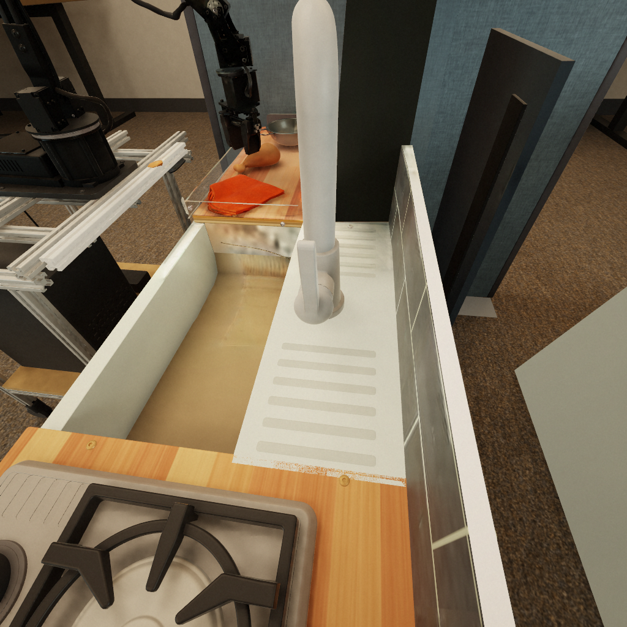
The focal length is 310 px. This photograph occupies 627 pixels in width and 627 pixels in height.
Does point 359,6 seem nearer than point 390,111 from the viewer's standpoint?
Yes

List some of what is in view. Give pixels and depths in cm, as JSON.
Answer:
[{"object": "tap lever", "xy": [310, 292], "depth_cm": 22.6}, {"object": "chicken leg", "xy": [255, 159], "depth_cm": 53.9}, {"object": "tap spout", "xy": [309, 36], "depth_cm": 17.1}]

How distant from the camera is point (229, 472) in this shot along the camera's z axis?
214 millimetres

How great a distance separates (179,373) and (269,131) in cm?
49.5

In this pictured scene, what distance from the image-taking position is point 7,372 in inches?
35.84

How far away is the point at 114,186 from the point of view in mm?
519

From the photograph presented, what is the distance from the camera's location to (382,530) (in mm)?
189

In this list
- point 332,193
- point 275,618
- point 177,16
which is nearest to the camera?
point 275,618

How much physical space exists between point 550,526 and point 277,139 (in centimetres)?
94.7

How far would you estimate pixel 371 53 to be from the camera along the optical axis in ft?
0.962

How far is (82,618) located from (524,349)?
1.059 metres

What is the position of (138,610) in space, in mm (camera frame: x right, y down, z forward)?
(-88, 149, 155)

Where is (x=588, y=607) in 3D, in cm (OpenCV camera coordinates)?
(48.2, 51.6, 54.1)

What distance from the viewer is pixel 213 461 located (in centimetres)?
21.9

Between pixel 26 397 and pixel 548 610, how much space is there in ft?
3.828

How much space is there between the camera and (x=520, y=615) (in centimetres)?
53.7

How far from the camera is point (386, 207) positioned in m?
0.409

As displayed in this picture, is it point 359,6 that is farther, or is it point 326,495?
point 359,6
